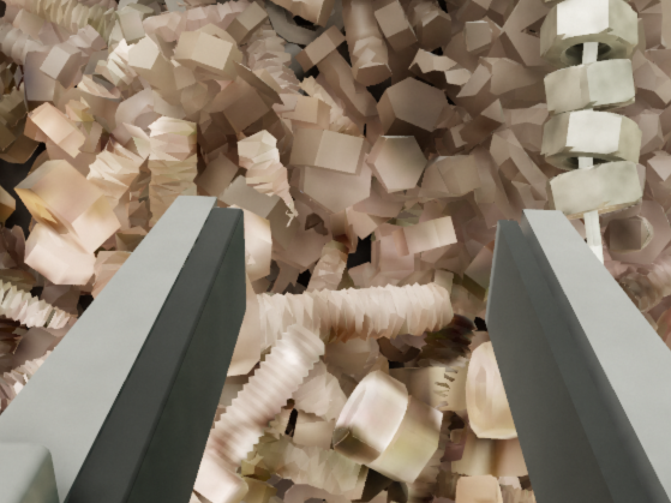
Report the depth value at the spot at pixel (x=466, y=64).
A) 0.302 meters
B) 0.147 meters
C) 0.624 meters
B
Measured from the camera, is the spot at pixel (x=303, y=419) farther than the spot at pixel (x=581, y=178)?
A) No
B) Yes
B
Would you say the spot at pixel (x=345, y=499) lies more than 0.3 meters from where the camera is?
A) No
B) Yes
A
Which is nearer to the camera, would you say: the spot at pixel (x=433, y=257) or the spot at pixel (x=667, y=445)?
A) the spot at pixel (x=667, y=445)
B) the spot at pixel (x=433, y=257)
A
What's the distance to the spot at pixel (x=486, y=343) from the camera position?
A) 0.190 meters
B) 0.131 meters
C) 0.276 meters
B
